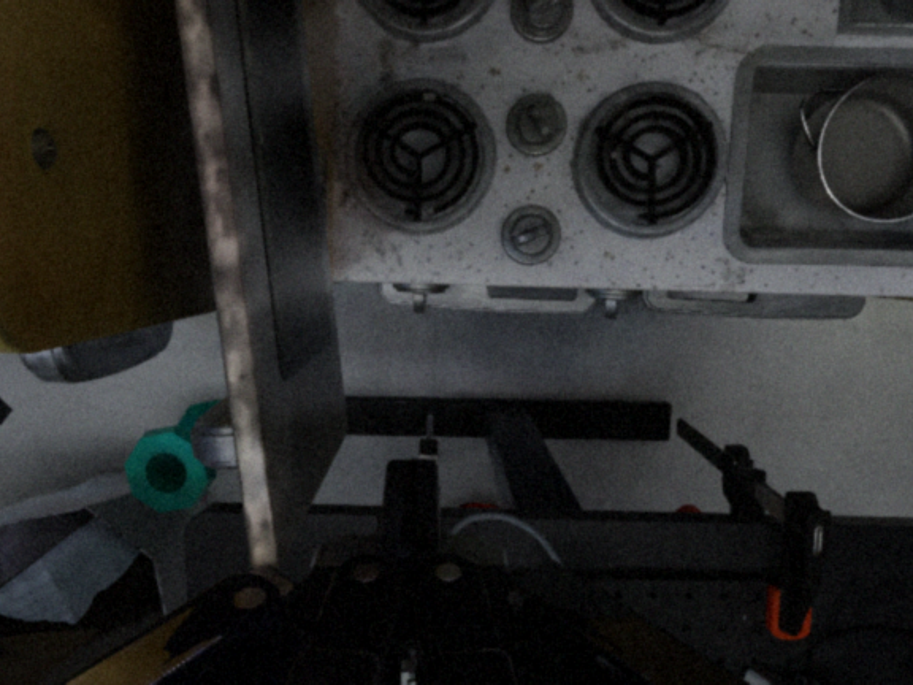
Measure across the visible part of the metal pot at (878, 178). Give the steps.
True span ~ 12.8 cm
Edge pixels: (863, 81), (897, 220)
Span in pixels = sqrt((897 - 863)**2 + (220 - 81)**2) = 143 px
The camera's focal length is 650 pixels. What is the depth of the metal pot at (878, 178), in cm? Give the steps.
Distance = focal length * true span / span in pixels = 650 * 12.8 / 143 = 58.2 cm
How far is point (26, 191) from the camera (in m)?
0.151
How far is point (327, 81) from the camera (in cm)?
53.4
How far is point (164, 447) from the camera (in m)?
0.986
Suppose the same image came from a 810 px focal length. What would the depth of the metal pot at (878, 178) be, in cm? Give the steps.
Distance = focal length * true span / span in pixels = 810 * 12.8 / 143 = 72.5 cm
